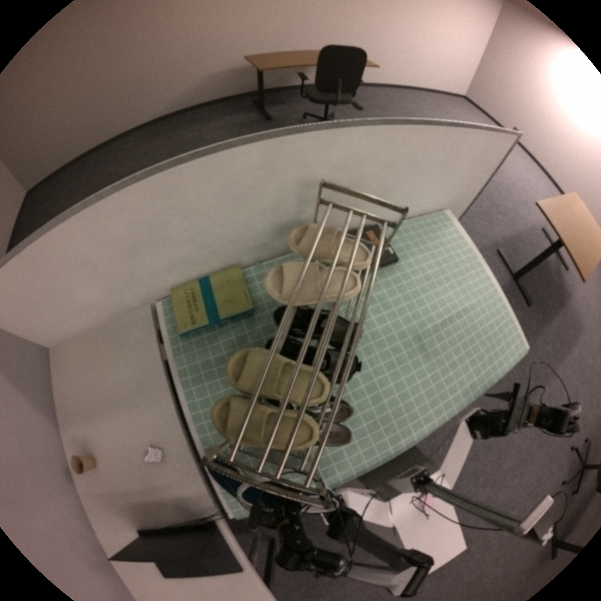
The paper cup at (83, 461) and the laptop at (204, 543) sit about 52 cm from each other.
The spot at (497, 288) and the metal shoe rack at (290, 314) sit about 100 cm from each other.
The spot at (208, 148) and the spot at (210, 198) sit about 15 cm from each other.
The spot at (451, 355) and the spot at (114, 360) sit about 127 cm from each other.
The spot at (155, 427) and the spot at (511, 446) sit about 237 cm from each other.
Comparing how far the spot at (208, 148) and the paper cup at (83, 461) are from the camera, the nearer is the spot at (208, 148).
